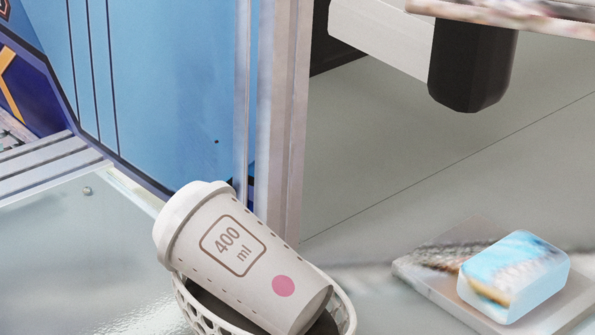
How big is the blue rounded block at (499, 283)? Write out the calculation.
Physical size ≈ 9.0 cm
Edges: (470, 304), (554, 246)
Size in the image = √((554 - 470)² + (304 - 246)²) = 102 px
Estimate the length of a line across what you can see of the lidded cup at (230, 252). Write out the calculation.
Physical size ≈ 14.7 cm
Edges: (167, 202), (315, 321)
Size in the image = √((315 - 167)² + (321 - 202)²) = 190 px
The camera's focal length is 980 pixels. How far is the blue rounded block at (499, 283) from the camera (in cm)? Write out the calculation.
Depth = focal length × physical size / size in the image = 980 × 9.0 / 102 = 86.5 cm
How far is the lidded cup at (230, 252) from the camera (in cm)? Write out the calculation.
Depth = focal length × physical size / size in the image = 980 × 14.7 / 190 = 75.8 cm
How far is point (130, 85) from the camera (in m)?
0.929
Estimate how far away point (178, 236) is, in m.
0.735
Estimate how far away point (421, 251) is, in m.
0.886
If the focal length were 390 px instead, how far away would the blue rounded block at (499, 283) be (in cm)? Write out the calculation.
Depth = focal length × physical size / size in the image = 390 × 9.0 / 102 = 34.4 cm
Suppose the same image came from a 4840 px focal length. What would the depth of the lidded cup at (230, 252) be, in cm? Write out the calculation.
Depth = focal length × physical size / size in the image = 4840 × 14.7 / 190 = 374.5 cm
